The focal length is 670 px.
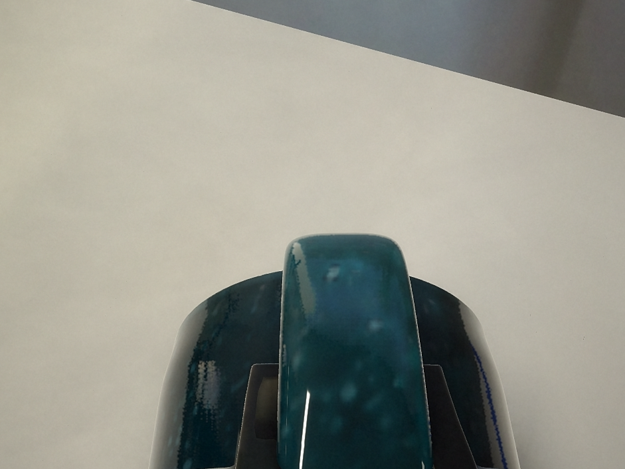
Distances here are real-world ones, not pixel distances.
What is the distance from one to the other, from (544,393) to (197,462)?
0.517 ft

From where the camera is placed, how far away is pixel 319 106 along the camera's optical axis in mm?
352

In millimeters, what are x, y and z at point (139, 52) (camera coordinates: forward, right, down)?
(383, -100, -105)

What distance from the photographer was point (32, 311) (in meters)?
0.28

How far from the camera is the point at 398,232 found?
0.30 m

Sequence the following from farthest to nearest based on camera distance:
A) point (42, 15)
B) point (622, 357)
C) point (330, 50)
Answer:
point (42, 15) > point (330, 50) > point (622, 357)

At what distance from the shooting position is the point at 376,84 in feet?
1.19

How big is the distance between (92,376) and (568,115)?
262mm

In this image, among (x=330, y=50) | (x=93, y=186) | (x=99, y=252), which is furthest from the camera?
(x=330, y=50)

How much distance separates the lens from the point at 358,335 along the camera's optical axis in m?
0.11

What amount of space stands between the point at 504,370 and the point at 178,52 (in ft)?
0.82

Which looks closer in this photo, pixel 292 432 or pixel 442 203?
pixel 292 432

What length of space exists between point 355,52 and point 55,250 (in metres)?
0.20

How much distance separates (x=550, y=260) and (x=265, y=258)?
124mm

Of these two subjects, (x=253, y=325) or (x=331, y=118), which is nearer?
(x=253, y=325)

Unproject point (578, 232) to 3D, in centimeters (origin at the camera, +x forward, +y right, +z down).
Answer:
(29.8, 11.9, -0.1)

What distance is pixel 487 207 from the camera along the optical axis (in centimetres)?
30.8

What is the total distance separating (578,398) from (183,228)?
0.18 metres

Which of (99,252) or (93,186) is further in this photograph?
(93,186)

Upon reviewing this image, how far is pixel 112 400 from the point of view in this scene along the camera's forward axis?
0.829 feet

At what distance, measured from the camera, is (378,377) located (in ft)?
0.34

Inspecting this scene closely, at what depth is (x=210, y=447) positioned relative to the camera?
0.14 metres

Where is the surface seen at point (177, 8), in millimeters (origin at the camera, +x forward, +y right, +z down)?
(409, -83, -139)
